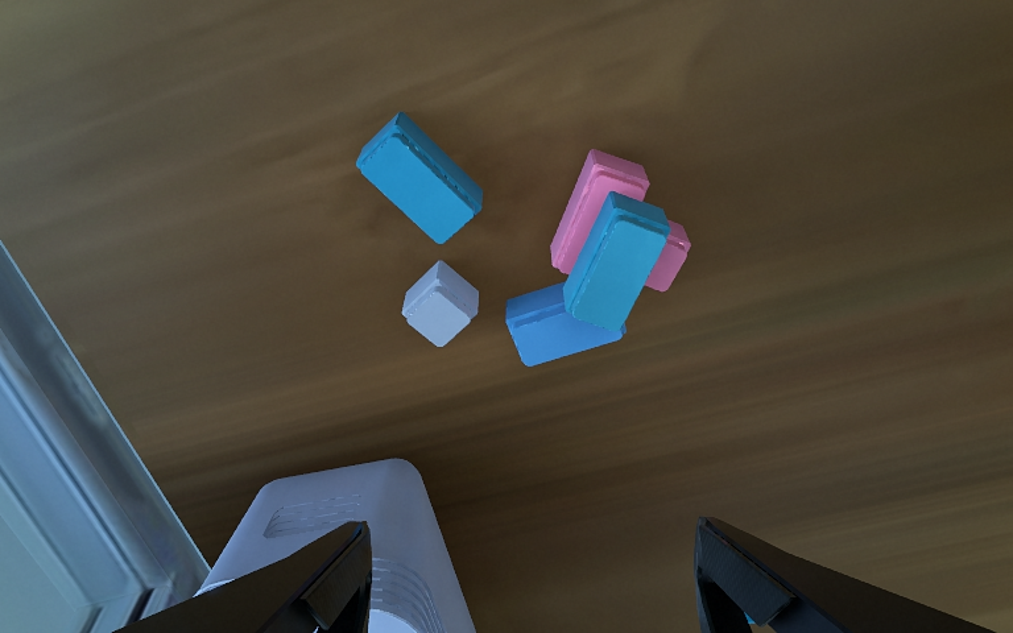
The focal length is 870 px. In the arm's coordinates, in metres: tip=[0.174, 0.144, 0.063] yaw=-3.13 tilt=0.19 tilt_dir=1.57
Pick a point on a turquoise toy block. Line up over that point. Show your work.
Turquoise toy block: at (617, 252)
Going straight down, the gripper lands at: (524, 259)
Gap right in the image ≈ 0.028 m
Gap up in the image ≈ 0.022 m
Image right, in the arm's axes = (cos(yaw), sin(yaw)) = (cos(-3.13), sin(-3.13)) = (-1.000, -0.012)
Image up, in the arm's axes = (-sin(yaw), cos(yaw)) = (0.012, -1.000)
Move = gap right × image right + gap up × image up = 0.028 × (-1.000, -0.012) + 0.022 × (0.012, -1.000) = (-0.028, -0.022) m
Goal = tip + move = (0.174, 0.144) + (-0.028, -0.022) = (0.146, 0.122) m
Length of the move = √((-0.028)² + (-0.022)²) = 0.036 m
Lined up before moving (within 0.02 m)? 0.036 ≥ 0.02, so no
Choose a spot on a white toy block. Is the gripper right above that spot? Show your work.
White toy block: at (431, 315)
Going straight down, the gripper lands at: (524, 259)
Gap right in the image ≈ -0.033 m
Gap up in the image ≈ -0.013 m
Image right, in the arm's axes = (cos(yaw), sin(yaw)) = (cos(-3.13), sin(-3.13)) = (-1.000, -0.012)
Image up, in the arm's axes = (-sin(yaw), cos(yaw)) = (0.012, -1.000)
Move = gap right × image right + gap up × image up = -0.033 × (-1.000, -0.012) + (-0.013) × (0.012, -1.000) = (0.033, 0.013) m
Goal = tip + move = (0.174, 0.144) + (0.033, 0.013) = (0.207, 0.157) m
Length of the move = √(0.033² + 0.013²) = 0.035 m
Lined up (within 0.02 m)? 0.035 ≥ 0.02, so no
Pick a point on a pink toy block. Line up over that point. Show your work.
Pink toy block: at (617, 174)
Going straight down, the gripper lands at: (524, 259)
Gap right in the image ≈ 0.030 m
Gap up in the image ≈ 0.039 m
Image right, in the arm's axes = (cos(yaw), sin(yaw)) = (cos(-3.13), sin(-3.13)) = (-1.000, -0.012)
Image up, in the arm's axes = (-sin(yaw), cos(yaw)) = (0.012, -1.000)
Move = gap right × image right + gap up × image up = 0.030 × (-1.000, -0.012) + 0.039 × (0.012, -1.000) = (-0.030, -0.039) m
Goal = tip + move = (0.174, 0.144) + (-0.030, -0.039) = (0.144, 0.105) m
Length of the move = √((-0.030)² + (-0.039)²) = 0.049 m
Lined up before moving (within 0.02 m)? 0.049 ≥ 0.02, so no
